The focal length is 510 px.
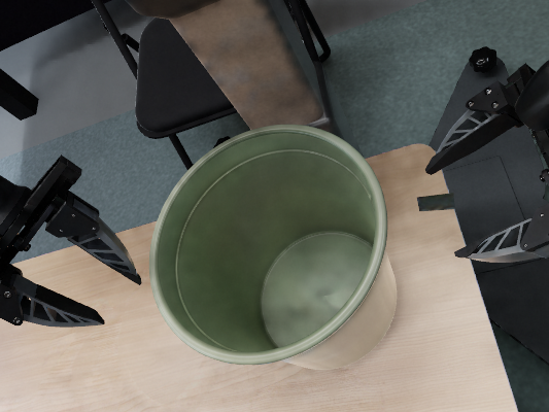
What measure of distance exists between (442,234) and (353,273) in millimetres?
109

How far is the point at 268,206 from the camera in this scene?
1.872 feet

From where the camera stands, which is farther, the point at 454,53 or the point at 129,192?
the point at 129,192

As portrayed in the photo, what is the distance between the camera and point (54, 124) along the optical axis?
1.935m

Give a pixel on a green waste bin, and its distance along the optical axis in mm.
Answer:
(316, 254), 622 mm

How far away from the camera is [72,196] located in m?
0.409

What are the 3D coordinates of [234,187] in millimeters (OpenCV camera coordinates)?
(-42, -19, 529)

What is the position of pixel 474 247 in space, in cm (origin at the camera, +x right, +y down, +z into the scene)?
(15.6, 3.3, 39.8)

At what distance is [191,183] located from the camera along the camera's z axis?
49.4cm

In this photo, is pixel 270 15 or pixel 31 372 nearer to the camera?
pixel 270 15

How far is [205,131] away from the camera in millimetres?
1624

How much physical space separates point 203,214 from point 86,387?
0.321 metres

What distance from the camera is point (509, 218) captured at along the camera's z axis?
3.586 ft

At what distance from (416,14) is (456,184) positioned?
0.616m

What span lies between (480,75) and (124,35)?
2.879 feet

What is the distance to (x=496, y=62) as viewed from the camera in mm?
1221

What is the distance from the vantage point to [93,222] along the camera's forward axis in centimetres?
39.1
